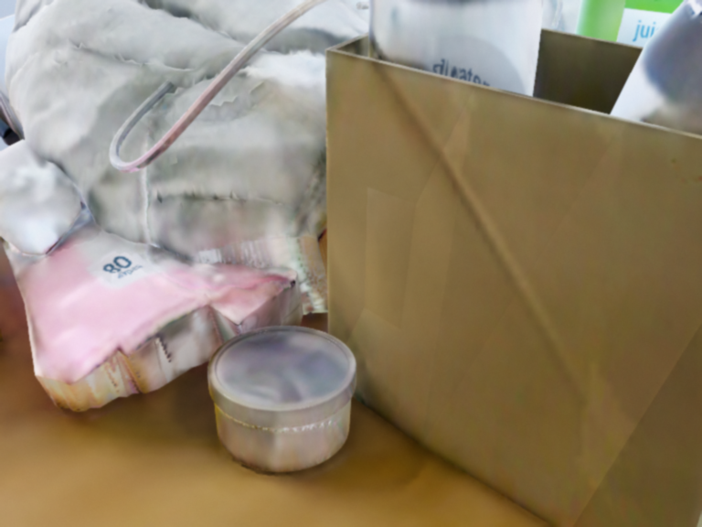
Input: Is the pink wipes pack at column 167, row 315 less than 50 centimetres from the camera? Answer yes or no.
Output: yes
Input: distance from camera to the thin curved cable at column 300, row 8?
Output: 30.0 centimetres
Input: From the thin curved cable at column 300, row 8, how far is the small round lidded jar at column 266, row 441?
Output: 16.6 centimetres
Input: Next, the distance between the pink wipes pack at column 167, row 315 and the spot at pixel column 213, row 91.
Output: 11.9 centimetres
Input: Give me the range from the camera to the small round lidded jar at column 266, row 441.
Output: 34.5 centimetres
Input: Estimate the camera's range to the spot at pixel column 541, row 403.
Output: 31.9 centimetres
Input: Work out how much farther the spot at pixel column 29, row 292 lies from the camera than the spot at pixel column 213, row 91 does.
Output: 10.1 centimetres
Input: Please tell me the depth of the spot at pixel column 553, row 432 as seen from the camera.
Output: 31.8 centimetres
